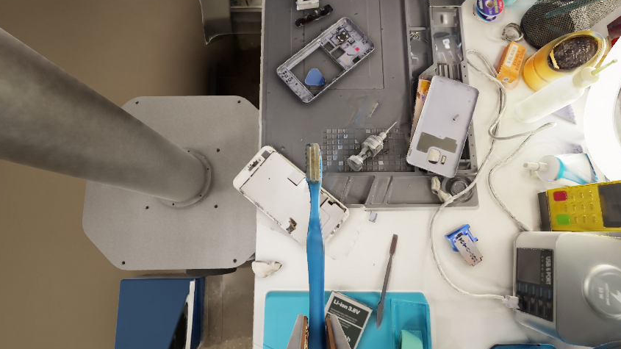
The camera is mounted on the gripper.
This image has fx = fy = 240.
(1) Distance, please: fingertips to the lavender phone back cover seen at [451, 97]. (in centimeters)
Solution: 36.5 centimeters
(2) do i go right to grab the yellow card reader? Answer yes or no.
Solution: yes
(3) Determine how far the end effector tips are from the silver charging station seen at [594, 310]. (in centimeters)
Solution: 32.9 centimeters
(4) Distance from the jaw tips to the yellow card reader along the approach axis (centimeters)?
Solution: 11.1 centimeters
